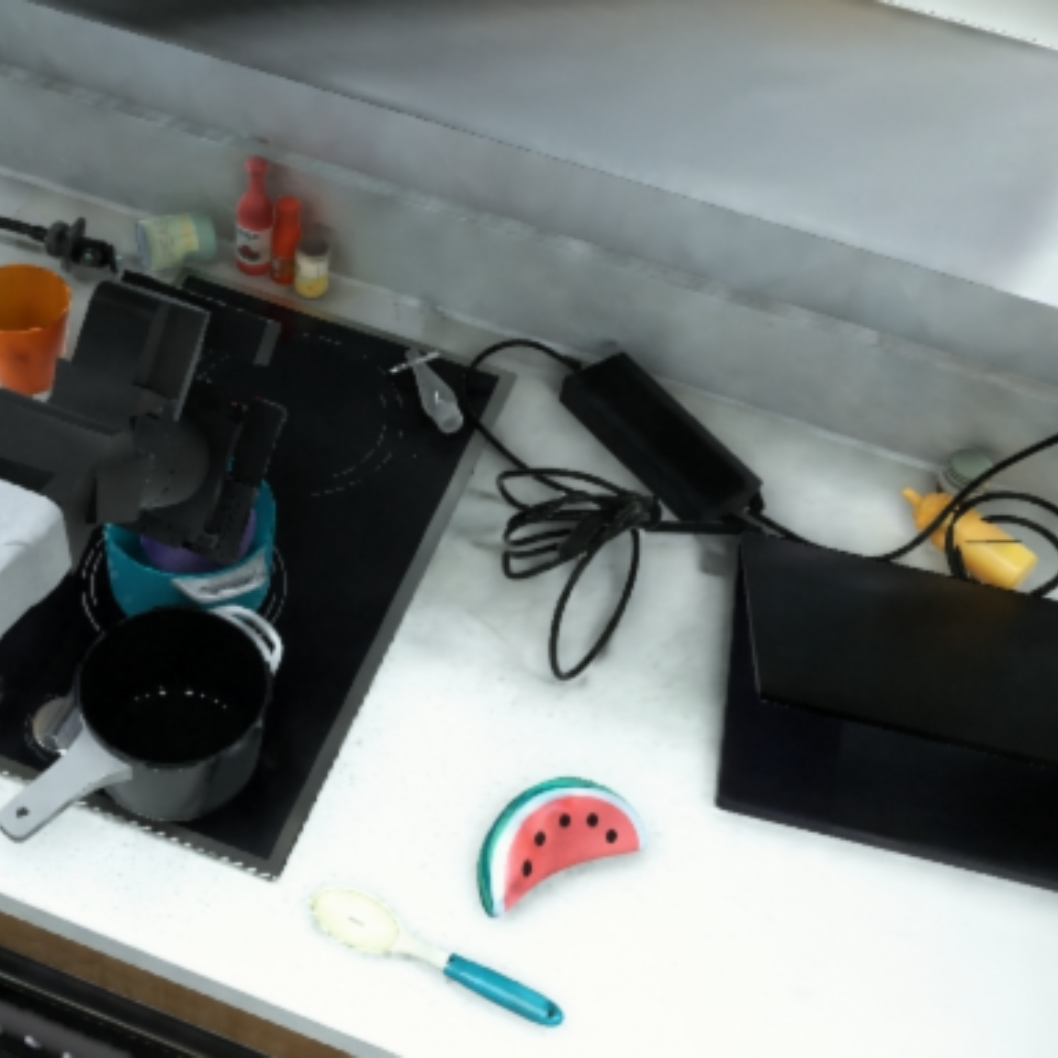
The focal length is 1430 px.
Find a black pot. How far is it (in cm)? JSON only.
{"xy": [194, 728], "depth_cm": 92.4}
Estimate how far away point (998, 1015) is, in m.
0.86
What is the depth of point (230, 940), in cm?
84.1
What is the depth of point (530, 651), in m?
1.00
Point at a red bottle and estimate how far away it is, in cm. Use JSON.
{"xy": [260, 205], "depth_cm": 118.1}
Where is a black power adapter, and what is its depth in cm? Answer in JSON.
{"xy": [698, 469], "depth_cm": 109.4}
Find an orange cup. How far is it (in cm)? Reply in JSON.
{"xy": [28, 307], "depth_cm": 111.7}
